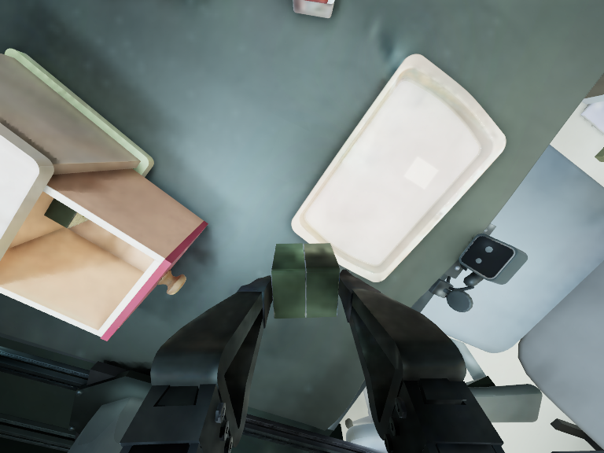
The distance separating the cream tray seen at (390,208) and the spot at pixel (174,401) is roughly 25.2 centimeters.
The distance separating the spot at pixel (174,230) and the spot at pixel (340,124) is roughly 20.3 centimeters.
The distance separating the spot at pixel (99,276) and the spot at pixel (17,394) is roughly 35.6 centimeters.
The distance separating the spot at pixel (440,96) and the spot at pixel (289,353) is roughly 38.7 centimeters.
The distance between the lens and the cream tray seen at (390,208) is 25.4 centimeters.
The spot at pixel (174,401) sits 6.1 centimeters from the camera.
